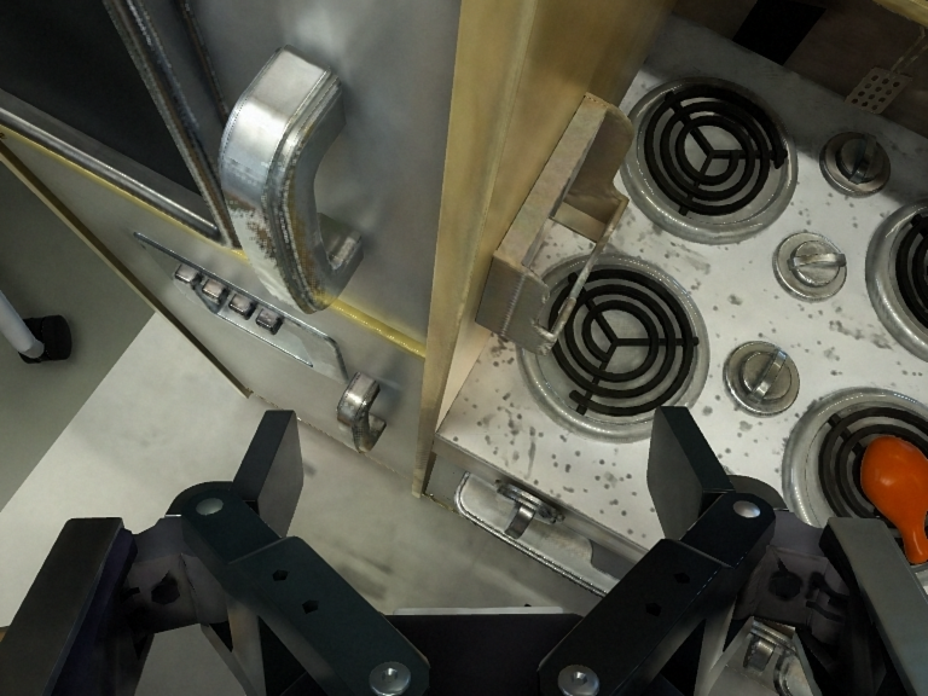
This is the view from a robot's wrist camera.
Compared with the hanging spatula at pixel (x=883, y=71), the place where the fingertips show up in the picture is lower.
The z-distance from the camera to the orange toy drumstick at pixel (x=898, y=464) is 0.49 m.
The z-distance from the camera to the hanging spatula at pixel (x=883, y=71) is 0.50 m.
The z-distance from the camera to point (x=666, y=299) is 0.53 m.
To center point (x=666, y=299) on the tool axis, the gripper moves 0.14 m to the right and 0.10 m down.
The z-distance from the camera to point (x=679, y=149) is 0.56 m.
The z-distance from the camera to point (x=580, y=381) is 0.51 m.
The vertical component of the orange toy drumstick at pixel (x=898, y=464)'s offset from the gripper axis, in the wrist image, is 0.17 m down.
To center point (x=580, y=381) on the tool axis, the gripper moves 0.07 m to the right and 0.14 m down.
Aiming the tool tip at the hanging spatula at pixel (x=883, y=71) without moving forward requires 0.26 m to the right and 0.04 m up.
